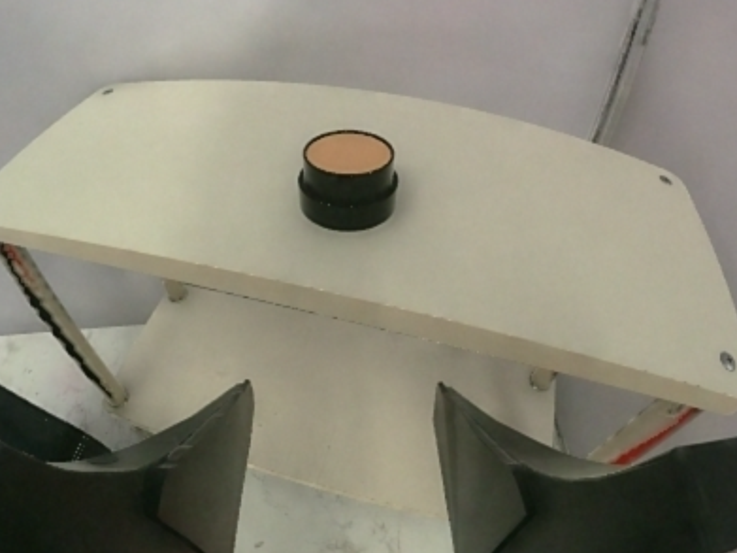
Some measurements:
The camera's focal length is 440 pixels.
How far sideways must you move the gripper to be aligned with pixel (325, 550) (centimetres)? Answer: 3.1 centimetres to the left
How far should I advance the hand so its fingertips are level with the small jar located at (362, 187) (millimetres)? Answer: 77 millimetres
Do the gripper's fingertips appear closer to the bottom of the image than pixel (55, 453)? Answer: nope
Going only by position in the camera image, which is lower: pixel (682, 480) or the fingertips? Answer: pixel (682, 480)
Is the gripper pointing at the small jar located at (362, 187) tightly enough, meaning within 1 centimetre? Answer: nope
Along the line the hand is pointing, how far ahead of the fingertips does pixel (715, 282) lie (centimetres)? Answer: 6.1 centimetres
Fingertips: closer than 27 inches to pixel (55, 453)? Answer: yep
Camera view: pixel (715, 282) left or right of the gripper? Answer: right
